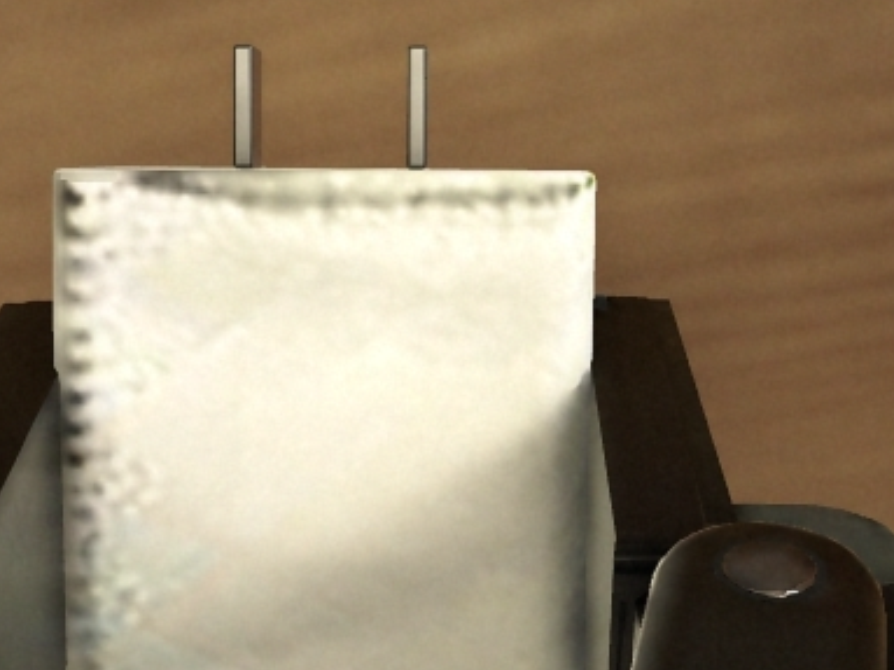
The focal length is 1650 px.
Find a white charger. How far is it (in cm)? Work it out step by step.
Location: (316, 643)
Endpoints: (61, 443), (588, 443)
Size in the image = 588 − 61 = 527 px
True size ≈ 3.6 cm
Depth = focal length × true size / size in the image = 1650 × 3.6 / 527 = 11.3 cm
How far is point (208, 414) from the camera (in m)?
0.112
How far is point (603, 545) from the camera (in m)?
0.101
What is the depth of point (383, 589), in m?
0.113
